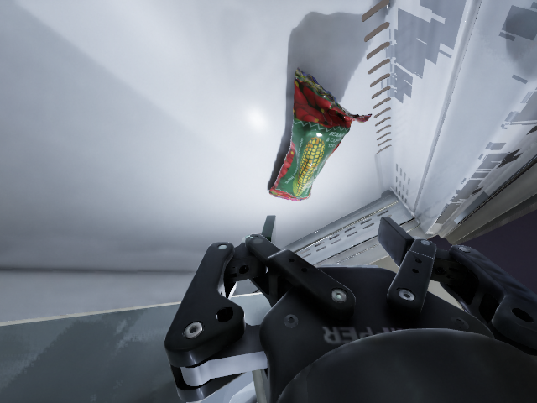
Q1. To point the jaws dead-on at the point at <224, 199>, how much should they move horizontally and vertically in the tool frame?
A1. The sideways and vertical offset from the gripper's axis to the point at <224, 199> is 0.126 meters left and 0.018 meters down.

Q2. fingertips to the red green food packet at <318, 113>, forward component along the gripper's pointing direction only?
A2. Projected onto the approach axis, the distance from the fingertips to the red green food packet comes to 0.025 meters.

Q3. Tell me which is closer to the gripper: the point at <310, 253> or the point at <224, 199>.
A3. Of the point at <310, 253> and the point at <224, 199>, the one closer to the gripper's fingertips is the point at <224, 199>.

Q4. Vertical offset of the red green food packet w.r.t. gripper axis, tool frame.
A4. The up/down offset of the red green food packet from the tool axis, in the gripper's frame, is 0.089 meters up.

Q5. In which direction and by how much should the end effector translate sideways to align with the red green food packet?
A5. The left/right gap between the gripper fingers and the red green food packet measures 0.006 meters left.

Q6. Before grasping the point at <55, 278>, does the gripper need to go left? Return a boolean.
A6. true

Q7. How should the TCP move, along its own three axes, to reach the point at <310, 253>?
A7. The fingertips will meet the point at <310, 253> after a gripper-frame move of 0.019 meters right, 0.233 meters down and 0.288 meters forward.

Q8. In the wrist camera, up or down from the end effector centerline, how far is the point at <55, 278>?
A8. Aligning the fingers with the point at <55, 278>, as seen in the wrist camera, takes a vertical move of 0.128 meters down.

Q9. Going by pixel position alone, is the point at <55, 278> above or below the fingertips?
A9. The point at <55, 278> appears below the fingertips in the shot.

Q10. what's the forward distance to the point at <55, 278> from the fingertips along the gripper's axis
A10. Counting only the direction the gripper points, the point at <55, 278> is ahead of the jaw tips by 0.079 meters.

